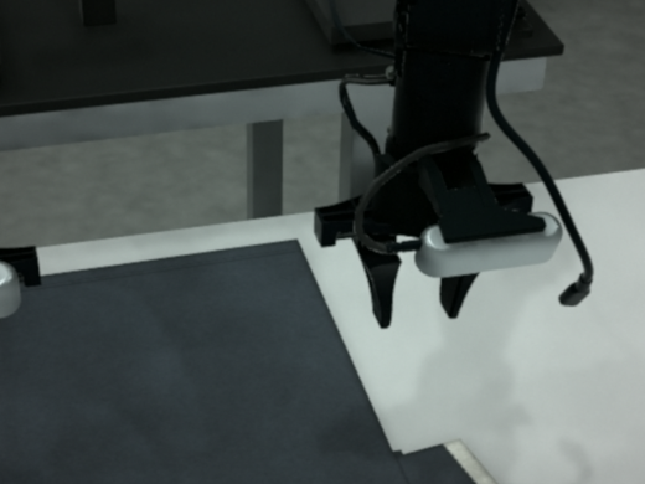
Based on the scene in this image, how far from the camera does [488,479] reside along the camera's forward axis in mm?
955

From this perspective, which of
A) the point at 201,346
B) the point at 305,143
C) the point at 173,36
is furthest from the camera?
the point at 305,143

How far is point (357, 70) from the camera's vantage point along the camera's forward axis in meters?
1.191

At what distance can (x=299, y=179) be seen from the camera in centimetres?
260.0

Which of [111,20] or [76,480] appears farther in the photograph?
[111,20]

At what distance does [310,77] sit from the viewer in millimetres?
1183

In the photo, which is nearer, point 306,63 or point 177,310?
point 177,310

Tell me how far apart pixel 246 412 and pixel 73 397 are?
12.8cm

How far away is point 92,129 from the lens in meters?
1.171

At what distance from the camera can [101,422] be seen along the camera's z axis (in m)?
0.989

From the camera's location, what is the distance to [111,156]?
8.680 ft

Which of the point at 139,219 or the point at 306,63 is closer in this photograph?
the point at 306,63

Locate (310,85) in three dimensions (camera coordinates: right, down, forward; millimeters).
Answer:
(-10, -136, 1202)

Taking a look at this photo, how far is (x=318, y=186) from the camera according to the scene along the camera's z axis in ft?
8.469

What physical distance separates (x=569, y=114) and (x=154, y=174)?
0.858m

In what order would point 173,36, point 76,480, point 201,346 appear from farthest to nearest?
point 173,36 > point 201,346 > point 76,480

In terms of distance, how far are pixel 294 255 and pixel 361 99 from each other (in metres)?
0.162

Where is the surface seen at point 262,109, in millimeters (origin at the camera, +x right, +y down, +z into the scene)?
(-52, -115, 1203)

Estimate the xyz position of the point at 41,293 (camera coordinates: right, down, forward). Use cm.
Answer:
(-22.6, 4.1, 110.7)

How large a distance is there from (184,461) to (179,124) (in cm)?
34.4

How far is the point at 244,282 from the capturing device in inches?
44.34

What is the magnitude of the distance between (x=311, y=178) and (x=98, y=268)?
1.485 metres

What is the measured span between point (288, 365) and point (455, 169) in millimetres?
260
